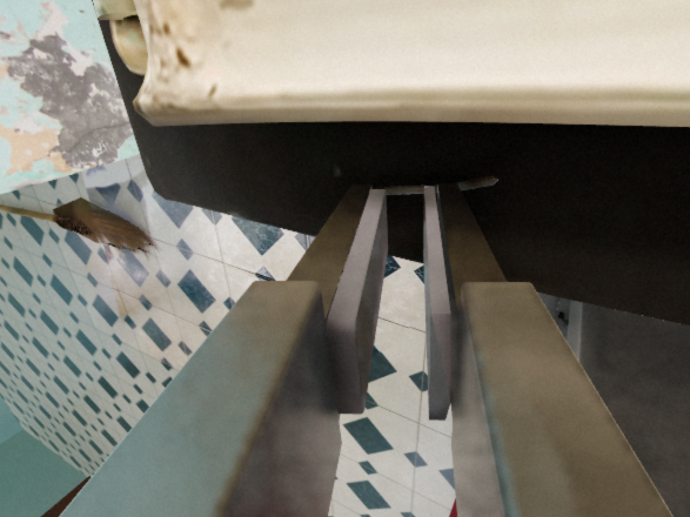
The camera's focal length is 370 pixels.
### Check the photo: how much farther is the brown grass broom at pixel column 96, row 221 than the spot at pixel column 637, row 505?
(a) 29 inches (b) 52 inches
(b) 52 inches

### How long would a straight line from the spot at pixel column 589, row 357 to the brown grass broom at pixel column 96, row 221 be?
(a) 57 inches (b) 13 inches (c) 27 inches
(a) 57 inches

### Tell me by how much the spot at pixel column 37, row 139 is farther from the camera than the spot at pixel column 534, row 227.
(a) 13 inches (b) 49 inches (c) 25 inches (d) 7 inches
(c) 25 inches

### How far from the camera would you say the spot at pixel column 352, row 501 is?
(a) 53 inches (b) 36 inches (c) 17 inches (d) 25 inches
(a) 53 inches

### The spot at pixel column 187, row 155 is how far from the camera?
(a) 3 inches (b) 5 inches
(b) 5 inches

